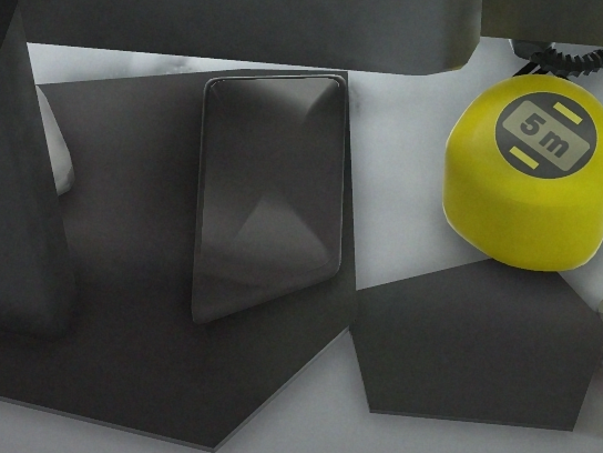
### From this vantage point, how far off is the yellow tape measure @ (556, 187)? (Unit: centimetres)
77.2 cm

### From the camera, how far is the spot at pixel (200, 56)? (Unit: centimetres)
69.1 cm

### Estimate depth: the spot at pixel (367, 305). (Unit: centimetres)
78.9 cm

